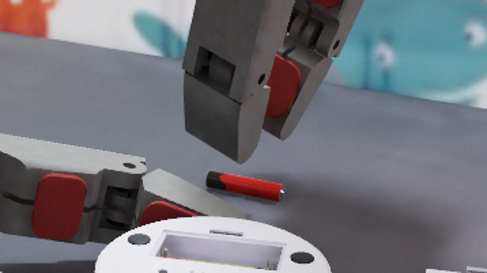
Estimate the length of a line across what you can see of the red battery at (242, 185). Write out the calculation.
Real size ≈ 4.4 cm
Edges: (207, 178), (284, 194)
Size in the image = √((284 − 207)² + (194 − 178)²) = 79 px
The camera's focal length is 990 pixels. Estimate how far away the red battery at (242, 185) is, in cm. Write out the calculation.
Distance from the camera = focal length × real size / size in the image = 990 × 4.4 / 79 = 55.1 cm
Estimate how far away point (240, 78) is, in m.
0.45
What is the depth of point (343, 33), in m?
0.52
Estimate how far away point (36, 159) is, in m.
0.42
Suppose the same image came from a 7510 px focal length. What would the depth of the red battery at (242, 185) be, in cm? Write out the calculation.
Distance from the camera = focal length × real size / size in the image = 7510 × 4.4 / 79 = 418.3 cm
